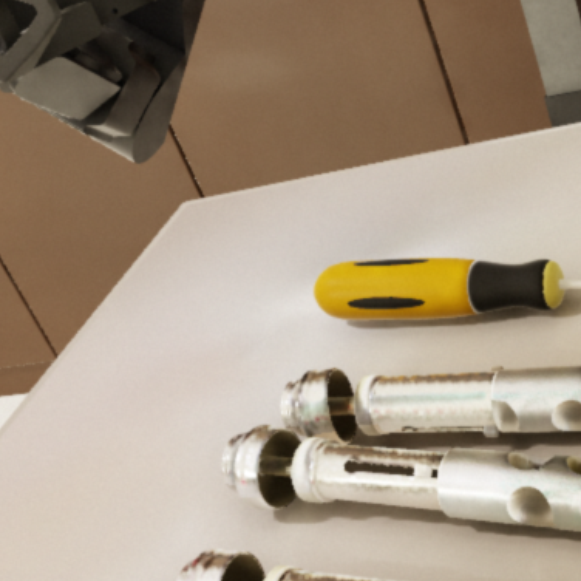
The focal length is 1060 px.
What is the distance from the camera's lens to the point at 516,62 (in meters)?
1.417

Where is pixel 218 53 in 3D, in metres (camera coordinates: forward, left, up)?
(1.558, 0.104, 0.347)

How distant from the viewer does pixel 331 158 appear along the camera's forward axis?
5.239 feet

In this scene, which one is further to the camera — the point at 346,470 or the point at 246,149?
the point at 246,149

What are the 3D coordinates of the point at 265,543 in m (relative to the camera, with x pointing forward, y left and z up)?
(0.283, 0.007, -0.067)

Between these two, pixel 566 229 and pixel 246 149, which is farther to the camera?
pixel 246 149

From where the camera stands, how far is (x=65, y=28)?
618 millimetres

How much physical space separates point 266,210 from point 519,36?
102.0 centimetres

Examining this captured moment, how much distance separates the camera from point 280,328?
37.8 cm

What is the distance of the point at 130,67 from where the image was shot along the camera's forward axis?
34.73 inches

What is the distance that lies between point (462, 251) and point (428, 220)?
0.034 meters

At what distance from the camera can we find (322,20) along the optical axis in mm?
1475

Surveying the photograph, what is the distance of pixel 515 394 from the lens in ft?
0.880

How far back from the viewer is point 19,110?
1.736 metres

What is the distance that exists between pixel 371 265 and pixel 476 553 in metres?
0.121

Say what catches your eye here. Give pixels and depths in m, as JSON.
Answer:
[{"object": "yellow handled screwdriver", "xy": [459, 295], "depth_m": 0.328}]

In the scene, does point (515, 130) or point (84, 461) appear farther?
point (515, 130)
